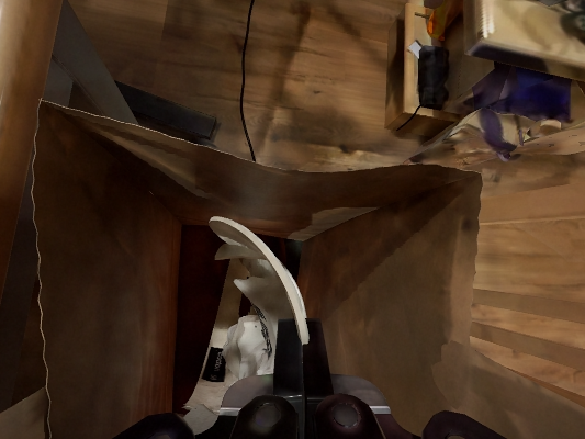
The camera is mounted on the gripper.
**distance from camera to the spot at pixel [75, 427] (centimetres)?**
8.9 centimetres

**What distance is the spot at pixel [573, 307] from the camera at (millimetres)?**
262 millimetres

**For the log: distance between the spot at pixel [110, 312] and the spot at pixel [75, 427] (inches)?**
1.9 inches

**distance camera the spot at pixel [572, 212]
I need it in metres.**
0.260 metres

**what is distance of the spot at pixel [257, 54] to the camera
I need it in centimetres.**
100.4 centimetres

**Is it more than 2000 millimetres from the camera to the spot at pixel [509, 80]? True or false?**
False

